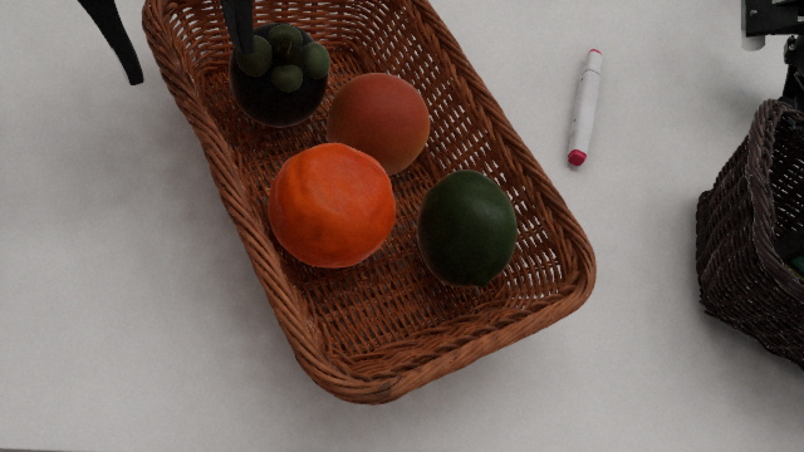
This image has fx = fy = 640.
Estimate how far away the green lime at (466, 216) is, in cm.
38.5
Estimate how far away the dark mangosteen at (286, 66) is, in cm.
41.0
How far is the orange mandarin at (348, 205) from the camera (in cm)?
36.5
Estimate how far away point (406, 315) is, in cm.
39.6
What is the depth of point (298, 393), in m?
0.365
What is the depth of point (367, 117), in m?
0.401
